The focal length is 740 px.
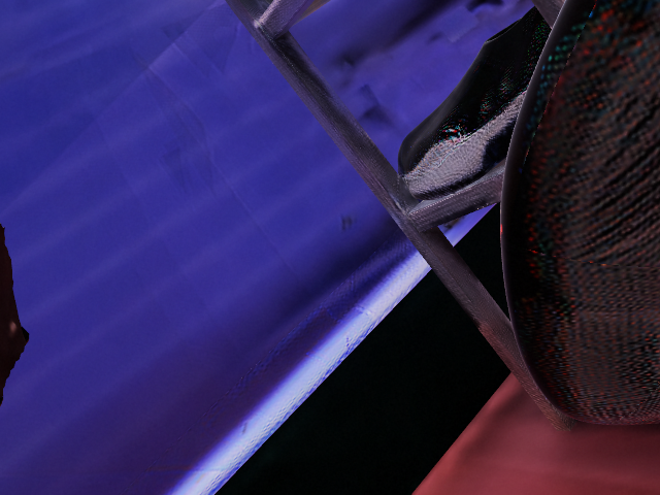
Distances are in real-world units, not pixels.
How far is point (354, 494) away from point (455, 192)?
27.3 centimetres

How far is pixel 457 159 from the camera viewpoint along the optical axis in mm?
446

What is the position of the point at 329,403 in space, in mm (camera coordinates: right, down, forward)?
(0, 126, 598)

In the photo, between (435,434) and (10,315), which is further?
(435,434)

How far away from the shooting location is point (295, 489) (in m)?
0.572

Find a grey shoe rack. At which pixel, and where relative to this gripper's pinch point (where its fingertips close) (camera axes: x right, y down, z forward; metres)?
(260, 22), offset (-0.054, -0.151, 0.398)

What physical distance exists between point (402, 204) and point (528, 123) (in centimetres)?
35.1

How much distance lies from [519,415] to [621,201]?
48.0cm

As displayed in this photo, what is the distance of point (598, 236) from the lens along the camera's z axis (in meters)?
0.164

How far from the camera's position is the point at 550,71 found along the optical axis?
15.2cm

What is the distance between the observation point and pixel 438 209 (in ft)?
1.582

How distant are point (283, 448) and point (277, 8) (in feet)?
1.065

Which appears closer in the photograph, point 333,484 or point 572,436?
point 572,436

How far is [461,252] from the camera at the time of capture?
0.682 m

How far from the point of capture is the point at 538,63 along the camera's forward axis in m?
0.158

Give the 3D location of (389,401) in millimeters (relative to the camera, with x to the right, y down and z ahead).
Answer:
(50, 130, 621)

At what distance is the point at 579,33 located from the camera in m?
0.145

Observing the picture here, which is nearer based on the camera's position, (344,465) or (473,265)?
(344,465)
